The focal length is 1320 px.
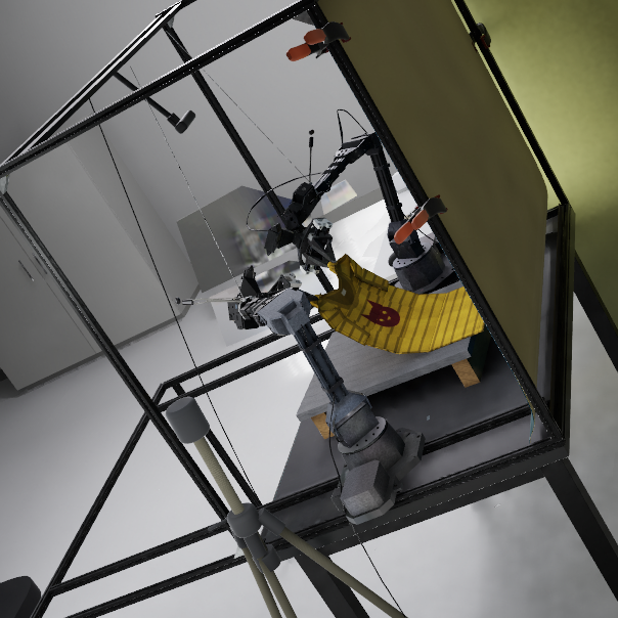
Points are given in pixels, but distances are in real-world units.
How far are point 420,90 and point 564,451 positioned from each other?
2.696 ft

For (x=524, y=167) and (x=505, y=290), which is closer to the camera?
(x=505, y=290)

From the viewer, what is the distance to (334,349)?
11.308 feet

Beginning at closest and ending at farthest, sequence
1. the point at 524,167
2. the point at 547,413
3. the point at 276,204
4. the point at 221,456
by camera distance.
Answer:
the point at 547,413
the point at 524,167
the point at 276,204
the point at 221,456

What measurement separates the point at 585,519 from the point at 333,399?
0.589m

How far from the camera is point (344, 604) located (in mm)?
2984

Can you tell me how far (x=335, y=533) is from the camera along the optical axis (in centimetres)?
284.1

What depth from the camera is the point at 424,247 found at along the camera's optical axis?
3692mm

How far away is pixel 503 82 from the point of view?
3549 millimetres

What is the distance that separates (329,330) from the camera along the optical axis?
3814 millimetres

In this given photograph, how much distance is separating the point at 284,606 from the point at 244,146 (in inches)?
57.13

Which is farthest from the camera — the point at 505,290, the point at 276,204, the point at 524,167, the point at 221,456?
the point at 221,456

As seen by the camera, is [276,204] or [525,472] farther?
[276,204]

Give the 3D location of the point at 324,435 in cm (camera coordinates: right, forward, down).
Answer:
(3.9, 324.6, 31.2)

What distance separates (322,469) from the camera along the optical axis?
3118 millimetres

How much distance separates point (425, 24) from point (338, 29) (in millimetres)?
844

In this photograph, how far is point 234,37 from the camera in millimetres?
2371

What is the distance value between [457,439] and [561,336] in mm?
367

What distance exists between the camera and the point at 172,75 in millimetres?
2426

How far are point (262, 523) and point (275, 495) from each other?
340 mm

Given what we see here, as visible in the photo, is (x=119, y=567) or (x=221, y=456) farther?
(x=221, y=456)

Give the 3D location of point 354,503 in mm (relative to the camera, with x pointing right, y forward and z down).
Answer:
(95, 2743, 407)

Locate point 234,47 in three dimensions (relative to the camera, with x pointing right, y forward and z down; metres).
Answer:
(-0.134, 2.379, -0.472)
